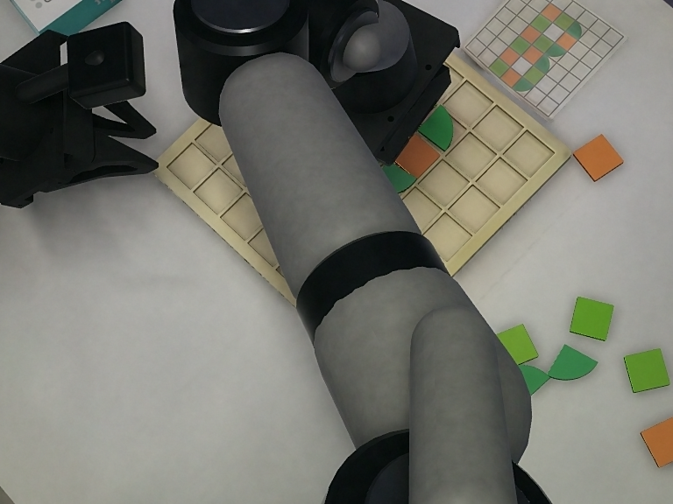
Prompt: Given 200cm, is the pattern card located at 531,58 nearer the camera than that?
Response: Yes

Prompt: Estimate depth: the loose quarter circle located at 575,360.
Response: 85.4cm

Prompt: What's the camera's distance to the orange square tile located at 595,153?
Response: 89.6cm

Prompt: distance from camera to the green quarter round tile located at 442,133?
Response: 90.4cm

Prompt: Between the spot at 489,475 and the green square tile located at 653,370, which is at greater depth?
Response: The green square tile located at 653,370

Prompt: From the spot at 102,125, how far is the green quarter round tile located at 442,133?
Response: 24.6cm

Prompt: Estimate, in the real 3D scene, the distance from the loose quarter circle located at 575,360 to the loose green square located at 583,321.
Response: 2.9cm

Prompt: How far is the loose green square located at 583,321 from where the picture was taken?
Response: 86.1cm

